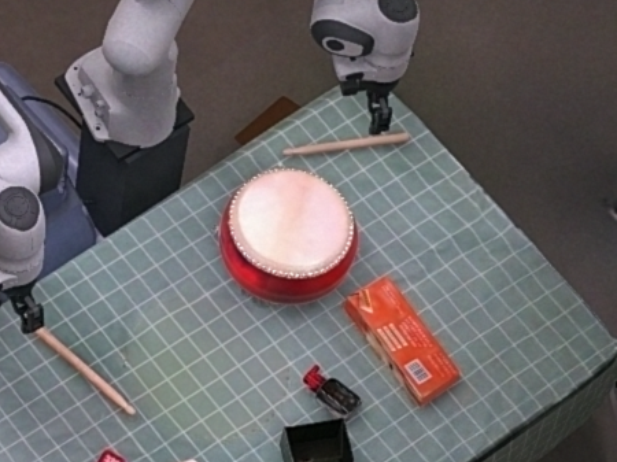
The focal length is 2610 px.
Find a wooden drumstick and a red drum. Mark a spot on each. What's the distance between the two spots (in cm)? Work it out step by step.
Wooden drumstick: at (377, 140), depth ≈ 476.0 cm
Red drum: at (288, 235), depth ≈ 452.1 cm
Offset in the image plane ≈ 25.3 cm
Depth offset = 476.0 − 452.1 = 23.9 cm
Total distance = √(offset in the image plane² + depth offset²) = √(25.3² + 23.9²) = 34.8 cm
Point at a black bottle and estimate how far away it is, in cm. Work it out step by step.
Pixel: (340, 407)
Opposite edges: (320, 386), (356, 414)
Size in the image = √((356 − 320)² + (414 − 386)²) = 46 px
True size ≈ 7.7 cm
Depth = focal length × true size ÷ size in the image = 2610 × 7.7 ÷ 46 = 436.9 cm
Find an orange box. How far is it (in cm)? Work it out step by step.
Pixel: (402, 339)
Opposite edges: (363, 289), (441, 392)
Size in the image = √((441 − 363)² + (392 − 289)²) = 129 px
True size ≈ 23.1 cm
Depth = focal length × true size ÷ size in the image = 2610 × 23.1 ÷ 129 = 467.4 cm
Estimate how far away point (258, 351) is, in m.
4.561
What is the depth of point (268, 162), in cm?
473.7
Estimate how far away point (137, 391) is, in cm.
450.5
